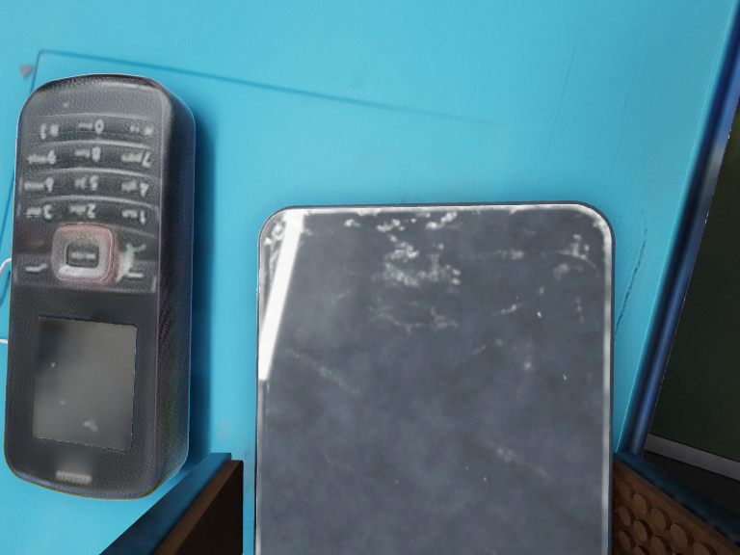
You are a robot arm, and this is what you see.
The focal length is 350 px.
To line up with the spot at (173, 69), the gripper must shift left.
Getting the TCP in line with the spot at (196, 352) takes 0.058 m to the left and 0.029 m up.
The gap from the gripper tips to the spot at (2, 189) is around 0.143 m.
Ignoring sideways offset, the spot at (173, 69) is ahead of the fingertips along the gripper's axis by 0.007 m.
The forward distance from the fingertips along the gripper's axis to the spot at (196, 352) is 0.006 m.
